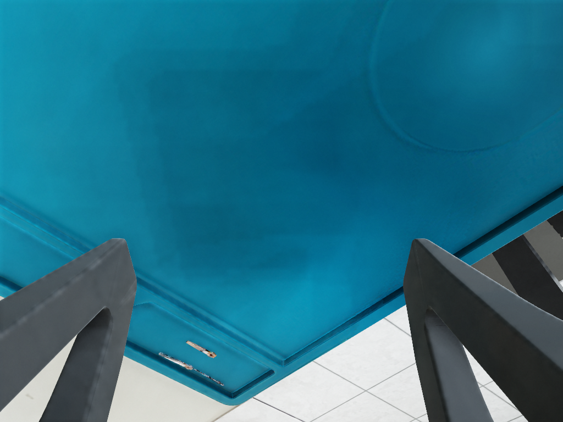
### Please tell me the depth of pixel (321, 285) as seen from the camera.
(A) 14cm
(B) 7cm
A

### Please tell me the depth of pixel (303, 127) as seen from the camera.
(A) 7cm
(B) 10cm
B

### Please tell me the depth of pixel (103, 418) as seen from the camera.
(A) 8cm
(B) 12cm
A

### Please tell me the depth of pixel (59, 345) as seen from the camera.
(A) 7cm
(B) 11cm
A

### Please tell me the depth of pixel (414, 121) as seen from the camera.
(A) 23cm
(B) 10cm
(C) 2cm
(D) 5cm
B

